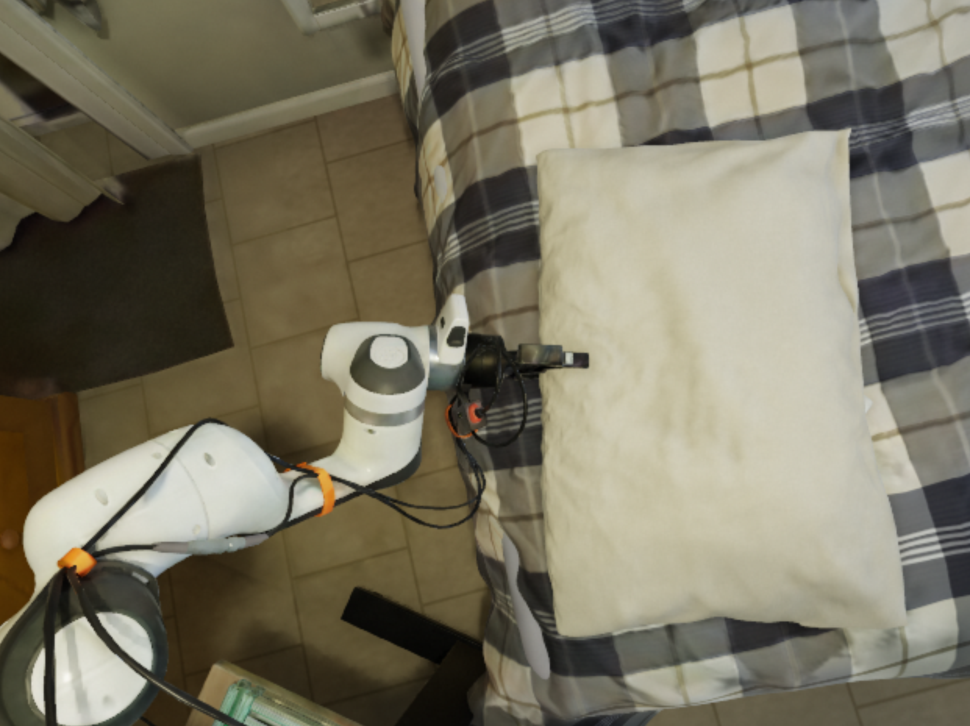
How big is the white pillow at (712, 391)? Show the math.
Actual size ≈ 66.3 cm
Edges: (696, 142), (728, 618)
Size in the image = √((728 − 696)² + (618 − 142)²) = 477 px
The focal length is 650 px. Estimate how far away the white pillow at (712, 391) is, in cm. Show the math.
Distance from the camera = focal length × actual size ÷ size in the image = 650 × 66.3 ÷ 477 = 90.3 cm
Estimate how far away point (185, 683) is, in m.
1.61
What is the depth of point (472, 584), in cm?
160.3
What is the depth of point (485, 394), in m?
1.04
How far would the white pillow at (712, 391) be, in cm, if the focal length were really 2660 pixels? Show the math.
Distance from the camera = focal length × actual size ÷ size in the image = 2660 × 66.3 ÷ 477 = 369.7 cm
